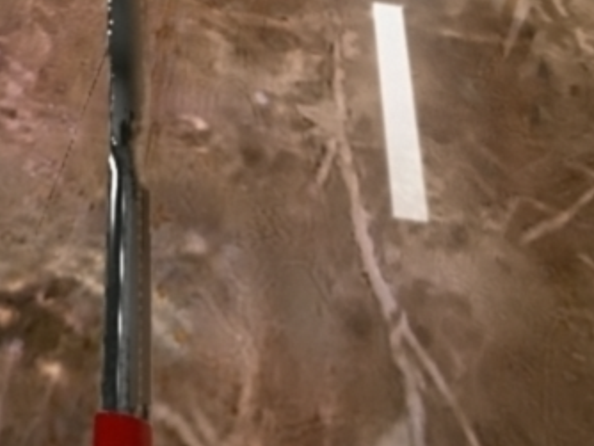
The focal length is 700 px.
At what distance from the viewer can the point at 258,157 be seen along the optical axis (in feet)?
0.822

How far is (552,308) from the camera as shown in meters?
0.254

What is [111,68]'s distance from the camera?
0.349 feet

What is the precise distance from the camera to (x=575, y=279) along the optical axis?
26.2 centimetres

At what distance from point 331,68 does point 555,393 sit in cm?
13.4

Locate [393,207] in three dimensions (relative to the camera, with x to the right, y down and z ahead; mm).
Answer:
(32, -7, 256)

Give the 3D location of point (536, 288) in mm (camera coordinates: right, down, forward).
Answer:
(76, 20, 256)

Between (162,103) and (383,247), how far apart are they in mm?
92

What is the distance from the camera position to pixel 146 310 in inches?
3.95

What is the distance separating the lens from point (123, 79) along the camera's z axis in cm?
10.9

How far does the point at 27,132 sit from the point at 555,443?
189mm

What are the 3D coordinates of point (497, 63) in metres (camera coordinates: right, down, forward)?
(0.081, -0.068, 0.305)

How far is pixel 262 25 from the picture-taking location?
282mm

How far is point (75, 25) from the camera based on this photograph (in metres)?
0.257

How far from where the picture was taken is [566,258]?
0.265 meters
